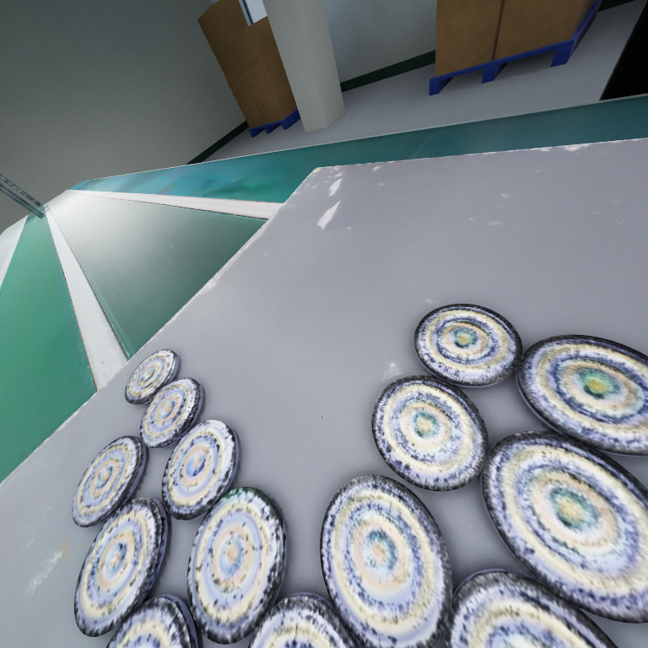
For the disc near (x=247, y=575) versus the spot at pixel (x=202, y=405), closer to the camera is the disc near (x=247, y=575).
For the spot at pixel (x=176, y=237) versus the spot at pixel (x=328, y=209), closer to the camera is the spot at pixel (x=328, y=209).
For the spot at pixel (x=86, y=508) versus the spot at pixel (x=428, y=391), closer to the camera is the spot at pixel (x=428, y=391).
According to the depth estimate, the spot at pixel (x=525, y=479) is 8 cm from the camera.
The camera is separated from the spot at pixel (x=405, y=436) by 10 cm.
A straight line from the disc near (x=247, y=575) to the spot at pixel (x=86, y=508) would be 11 cm long.
